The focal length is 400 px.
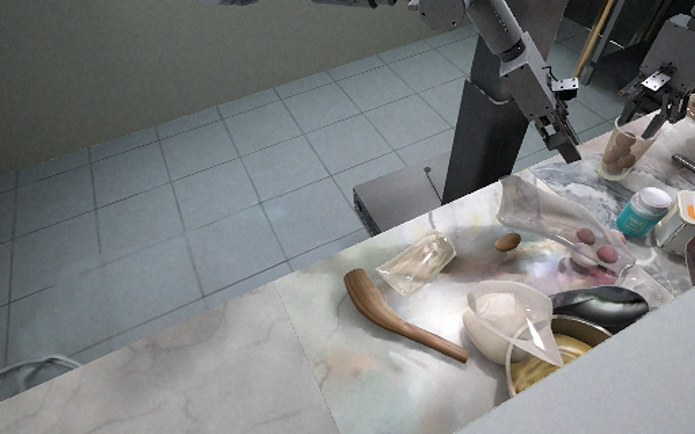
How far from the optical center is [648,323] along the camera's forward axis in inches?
14.75

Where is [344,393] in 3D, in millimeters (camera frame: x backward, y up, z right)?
(-655, -287, -6)

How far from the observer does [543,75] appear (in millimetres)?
603

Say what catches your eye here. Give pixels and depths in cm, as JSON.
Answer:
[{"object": "teal bottle", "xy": [640, 227], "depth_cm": 78.3}, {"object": "tall clear cup", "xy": [630, 147], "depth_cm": 82.1}, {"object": "long clear bag", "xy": [521, 210], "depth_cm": 67.5}, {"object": "wooden utensil", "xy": [387, 319], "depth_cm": 69.1}]

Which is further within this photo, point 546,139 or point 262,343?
point 262,343

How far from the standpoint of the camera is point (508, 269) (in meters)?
0.781

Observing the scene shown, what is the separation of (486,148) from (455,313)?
0.518 m

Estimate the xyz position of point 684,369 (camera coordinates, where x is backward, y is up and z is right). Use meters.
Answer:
(-0.348, -0.132, 0.291)

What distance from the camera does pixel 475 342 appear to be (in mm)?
671

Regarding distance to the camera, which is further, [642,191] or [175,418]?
[642,191]

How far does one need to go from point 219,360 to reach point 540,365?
1.732ft

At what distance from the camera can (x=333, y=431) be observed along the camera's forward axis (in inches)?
24.44

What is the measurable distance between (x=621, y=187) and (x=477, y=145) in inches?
13.60

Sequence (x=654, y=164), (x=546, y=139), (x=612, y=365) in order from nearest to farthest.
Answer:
1. (x=612, y=365)
2. (x=546, y=139)
3. (x=654, y=164)

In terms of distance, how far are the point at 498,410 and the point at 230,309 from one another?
0.548 meters

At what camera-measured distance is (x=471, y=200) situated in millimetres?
894

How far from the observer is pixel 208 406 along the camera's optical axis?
0.655m

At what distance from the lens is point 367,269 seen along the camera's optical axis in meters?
0.798
